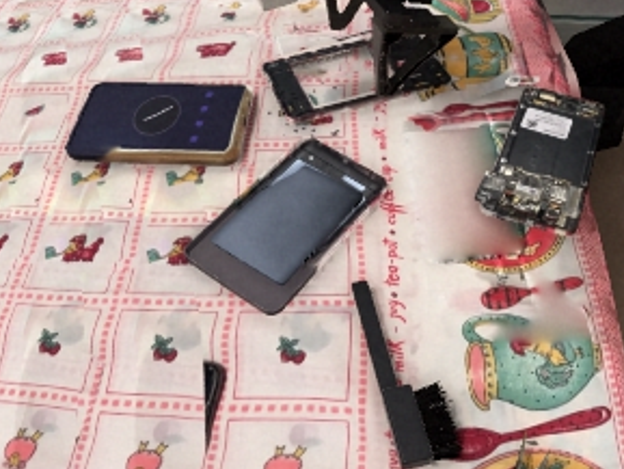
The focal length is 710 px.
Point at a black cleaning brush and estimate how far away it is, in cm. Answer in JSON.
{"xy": [419, 426], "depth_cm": 37.3}
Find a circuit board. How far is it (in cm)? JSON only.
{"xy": [527, 193], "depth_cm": 50.5}
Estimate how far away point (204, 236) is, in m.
0.48
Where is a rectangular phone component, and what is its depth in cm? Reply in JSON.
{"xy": [279, 245], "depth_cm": 47.9}
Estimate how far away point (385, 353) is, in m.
0.41
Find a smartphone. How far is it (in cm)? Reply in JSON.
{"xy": [156, 122], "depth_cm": 57.0}
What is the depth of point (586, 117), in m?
0.57
